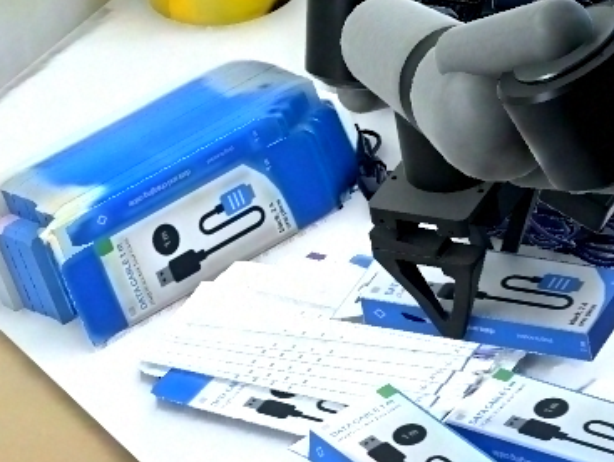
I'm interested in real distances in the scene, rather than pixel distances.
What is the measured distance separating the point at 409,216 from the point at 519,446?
8.11 inches

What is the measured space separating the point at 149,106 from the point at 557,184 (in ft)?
3.046

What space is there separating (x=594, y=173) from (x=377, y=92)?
224mm

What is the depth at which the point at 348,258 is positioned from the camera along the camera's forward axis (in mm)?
3482

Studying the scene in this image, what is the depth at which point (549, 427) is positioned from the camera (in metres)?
3.137

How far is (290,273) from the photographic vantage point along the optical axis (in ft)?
11.357

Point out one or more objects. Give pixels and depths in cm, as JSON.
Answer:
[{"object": "cable box", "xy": [511, 417], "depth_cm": 315.1}]

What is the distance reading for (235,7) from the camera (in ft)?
12.320

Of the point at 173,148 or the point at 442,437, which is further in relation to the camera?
the point at 173,148

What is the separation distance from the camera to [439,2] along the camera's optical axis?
3.671m

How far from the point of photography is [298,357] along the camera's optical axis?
3.371m

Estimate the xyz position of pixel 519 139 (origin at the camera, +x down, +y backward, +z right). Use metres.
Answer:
(-0.047, -2.664, 0.110)

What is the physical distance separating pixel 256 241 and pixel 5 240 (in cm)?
17.2

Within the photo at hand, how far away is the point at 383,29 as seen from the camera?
2.796m

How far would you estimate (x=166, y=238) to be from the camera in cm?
346.1

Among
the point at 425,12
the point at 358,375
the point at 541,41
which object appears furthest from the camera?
the point at 358,375

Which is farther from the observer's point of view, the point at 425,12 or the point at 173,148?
the point at 173,148

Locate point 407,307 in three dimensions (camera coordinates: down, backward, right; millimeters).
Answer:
(45, -3062, 60)
